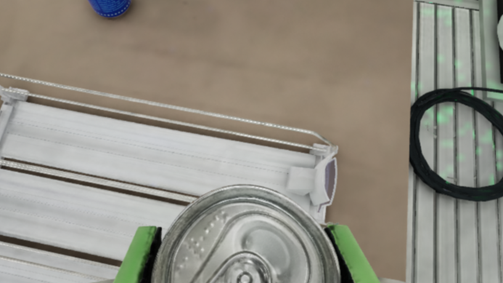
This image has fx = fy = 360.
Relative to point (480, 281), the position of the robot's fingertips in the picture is higher.
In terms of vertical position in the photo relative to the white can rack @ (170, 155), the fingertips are further down.
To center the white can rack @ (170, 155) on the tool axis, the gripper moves 2.8 inches left and 2.4 inches down.
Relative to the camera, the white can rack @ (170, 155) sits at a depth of 15.9 inches.
